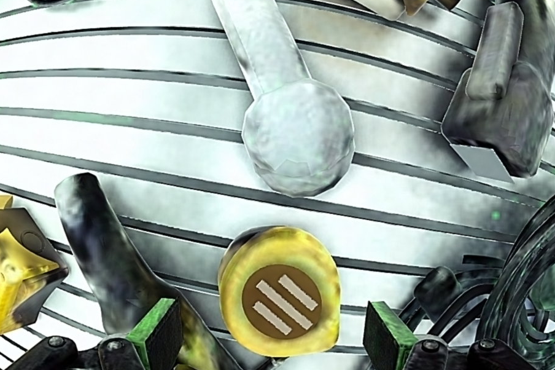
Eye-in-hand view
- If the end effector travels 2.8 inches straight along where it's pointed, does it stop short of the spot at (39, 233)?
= No.
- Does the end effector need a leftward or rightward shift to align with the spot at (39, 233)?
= left
